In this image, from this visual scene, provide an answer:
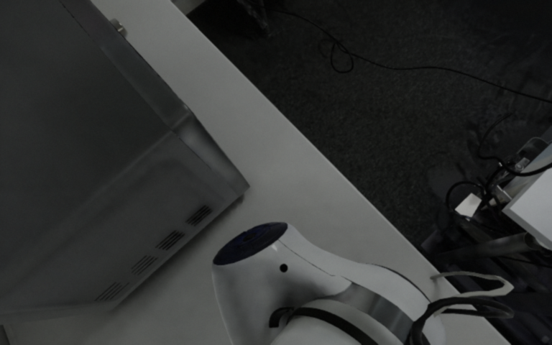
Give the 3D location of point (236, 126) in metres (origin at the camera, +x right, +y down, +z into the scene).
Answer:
(-0.070, -0.083, 0.577)

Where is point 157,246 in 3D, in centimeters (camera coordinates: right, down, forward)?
(-15.5, 9.7, 42.4)

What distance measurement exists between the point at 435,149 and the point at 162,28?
120.5 centimetres

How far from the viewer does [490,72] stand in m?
1.483

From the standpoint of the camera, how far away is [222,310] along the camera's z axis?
261mm

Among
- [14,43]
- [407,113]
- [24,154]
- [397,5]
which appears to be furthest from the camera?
[397,5]

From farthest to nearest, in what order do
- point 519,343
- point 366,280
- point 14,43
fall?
point 519,343
point 14,43
point 366,280

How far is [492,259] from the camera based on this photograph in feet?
3.765

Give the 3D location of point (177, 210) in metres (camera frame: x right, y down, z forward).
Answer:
(-0.119, 0.046, 0.393)

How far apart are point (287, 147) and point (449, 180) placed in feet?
3.547

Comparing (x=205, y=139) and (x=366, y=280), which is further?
(x=205, y=139)

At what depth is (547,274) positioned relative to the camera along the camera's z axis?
40.20 inches

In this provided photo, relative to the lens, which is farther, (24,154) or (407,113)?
(407,113)

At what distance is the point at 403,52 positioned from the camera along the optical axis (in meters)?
1.596

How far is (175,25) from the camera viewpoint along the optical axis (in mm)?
684

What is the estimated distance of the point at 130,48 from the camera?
0.330 m

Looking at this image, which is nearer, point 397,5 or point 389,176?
point 389,176

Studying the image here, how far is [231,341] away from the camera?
269 millimetres

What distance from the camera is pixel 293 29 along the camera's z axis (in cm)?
175.9

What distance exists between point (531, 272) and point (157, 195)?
1.204 metres

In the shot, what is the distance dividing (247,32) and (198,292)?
1.631 meters

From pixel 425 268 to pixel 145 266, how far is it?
0.388 m

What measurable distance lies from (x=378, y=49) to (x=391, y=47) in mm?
63
